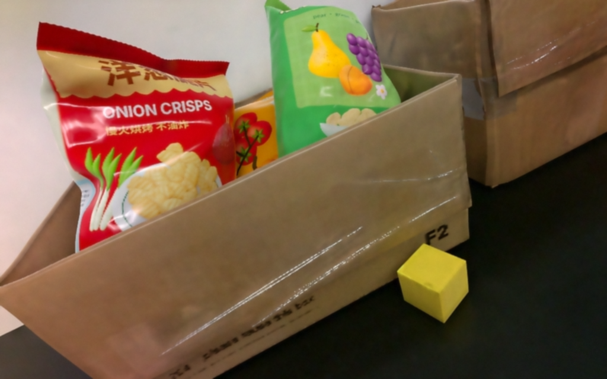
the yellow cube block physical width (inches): 2.0
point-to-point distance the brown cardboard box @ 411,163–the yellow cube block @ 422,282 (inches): 3.3
